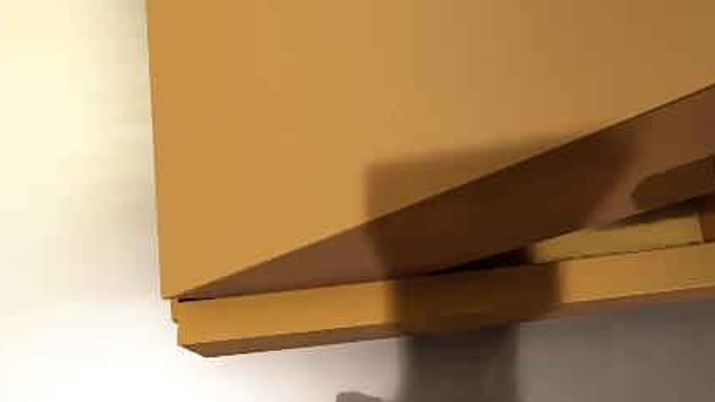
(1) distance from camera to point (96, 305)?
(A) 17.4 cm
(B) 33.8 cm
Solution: A
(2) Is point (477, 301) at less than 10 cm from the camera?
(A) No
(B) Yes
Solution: A
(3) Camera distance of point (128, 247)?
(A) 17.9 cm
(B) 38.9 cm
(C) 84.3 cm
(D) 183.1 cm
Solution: A
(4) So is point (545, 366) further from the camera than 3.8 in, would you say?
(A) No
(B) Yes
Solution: B
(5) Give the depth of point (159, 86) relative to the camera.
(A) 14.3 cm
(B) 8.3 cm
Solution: A
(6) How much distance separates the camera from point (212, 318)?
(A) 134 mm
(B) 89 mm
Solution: A
